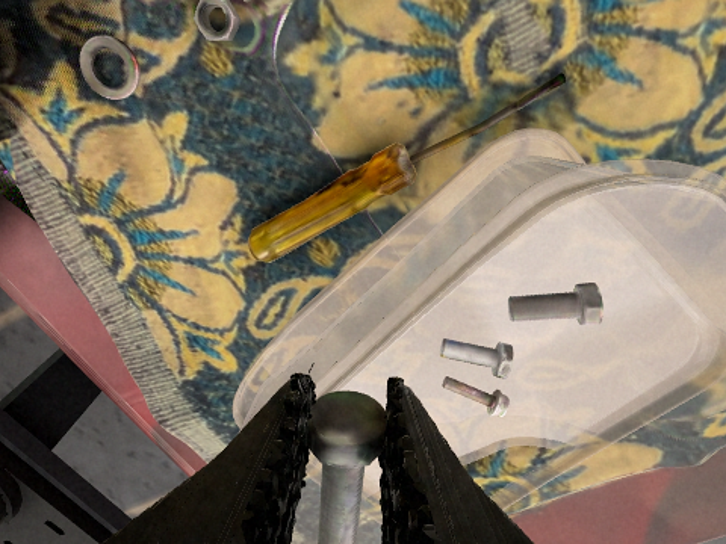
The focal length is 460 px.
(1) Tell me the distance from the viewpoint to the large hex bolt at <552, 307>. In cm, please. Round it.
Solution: Roughly 21 cm from the viewpoint.
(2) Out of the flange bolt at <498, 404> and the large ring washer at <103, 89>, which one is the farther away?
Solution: The flange bolt is the farther one.
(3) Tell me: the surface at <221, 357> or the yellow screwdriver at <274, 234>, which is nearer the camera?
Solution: It looks like the yellow screwdriver at <274, 234> is nearer.
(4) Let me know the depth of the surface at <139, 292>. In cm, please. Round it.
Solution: Its depth is about 23 cm.
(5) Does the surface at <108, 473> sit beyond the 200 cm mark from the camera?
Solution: No
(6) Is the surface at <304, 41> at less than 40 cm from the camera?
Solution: Yes
